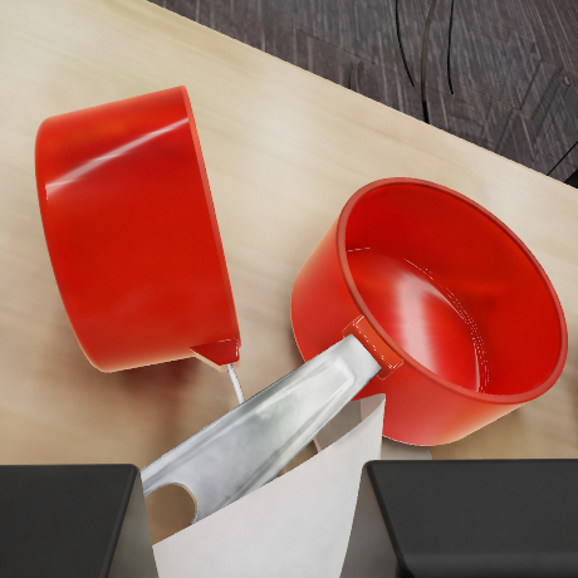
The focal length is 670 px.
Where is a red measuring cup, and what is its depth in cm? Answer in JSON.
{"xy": [101, 248], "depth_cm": 13.1}
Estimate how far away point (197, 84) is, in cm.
24.8
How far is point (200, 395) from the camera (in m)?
0.18
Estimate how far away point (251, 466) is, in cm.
13.7
